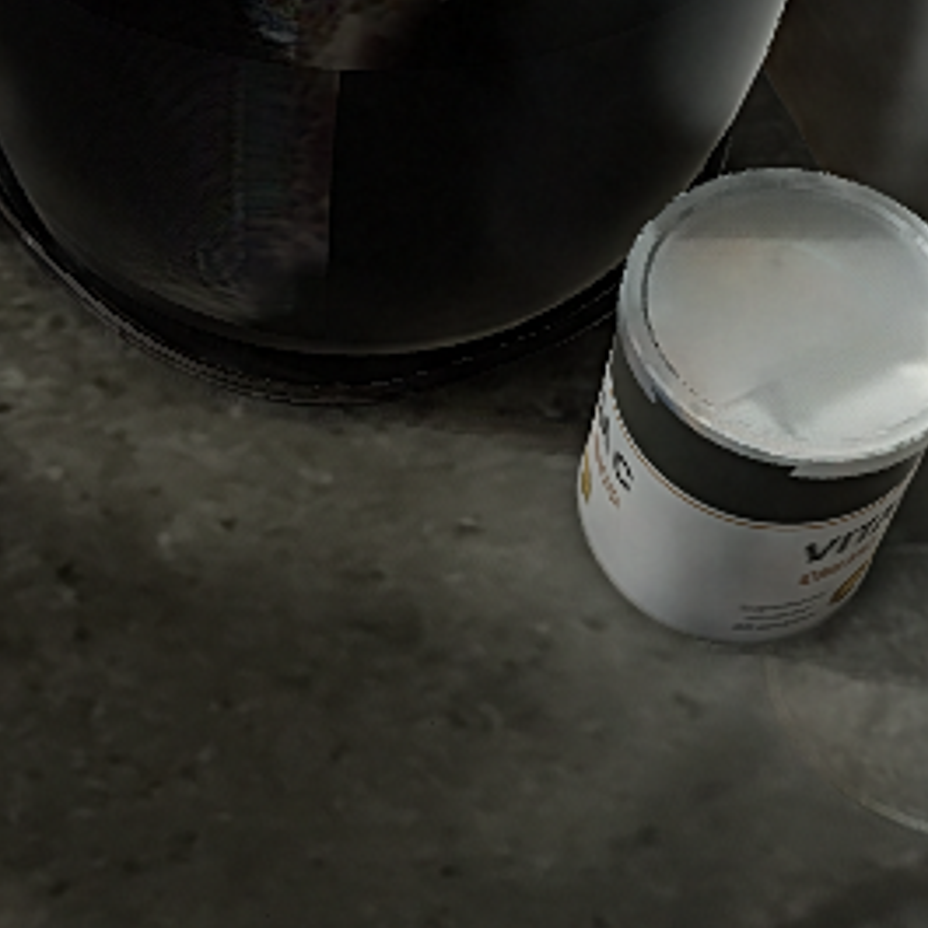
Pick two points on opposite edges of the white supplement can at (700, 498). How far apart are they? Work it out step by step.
Actual span ≈ 8.7 cm
Edge pixels: (585, 453), (867, 565)
Apparent span = √((867 - 585)² + (565 - 453)²) = 303 px
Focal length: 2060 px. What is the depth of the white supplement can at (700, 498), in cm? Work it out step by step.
Depth = focal length · actual span / apparent span = 2060 · 8.7 / 303 = 59.1 cm
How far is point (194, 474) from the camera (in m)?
0.629
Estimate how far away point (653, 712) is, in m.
0.597
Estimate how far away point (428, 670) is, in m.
0.599
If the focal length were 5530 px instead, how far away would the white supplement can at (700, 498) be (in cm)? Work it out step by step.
Depth = focal length · actual span / apparent span = 5530 · 8.7 / 303 = 158.8 cm
